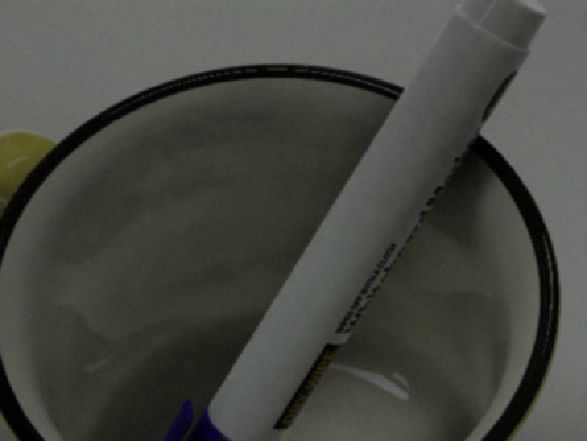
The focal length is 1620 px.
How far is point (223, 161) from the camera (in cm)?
30.1
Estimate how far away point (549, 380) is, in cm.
35.7
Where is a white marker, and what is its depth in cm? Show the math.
Location: (413, 137)
Edge pixels: (340, 193), (411, 238)
Apparent span = √((411 − 340)² + (238 − 193)²) = 84 px
Real span ≈ 1.4 cm
Depth = focal length × real span ÷ apparent span = 1620 × 1.4 ÷ 84 = 27.0 cm
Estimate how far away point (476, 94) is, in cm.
26.6
